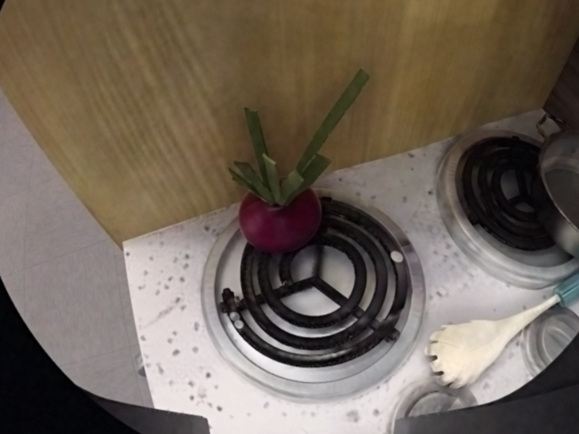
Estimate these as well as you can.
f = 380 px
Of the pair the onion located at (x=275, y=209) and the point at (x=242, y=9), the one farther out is the onion located at (x=275, y=209).
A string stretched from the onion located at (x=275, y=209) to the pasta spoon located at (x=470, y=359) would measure 132 mm.
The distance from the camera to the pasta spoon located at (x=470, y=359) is 175 mm.
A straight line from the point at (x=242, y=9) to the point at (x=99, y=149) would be 100 mm long.
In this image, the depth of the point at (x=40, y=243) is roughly 954 mm.
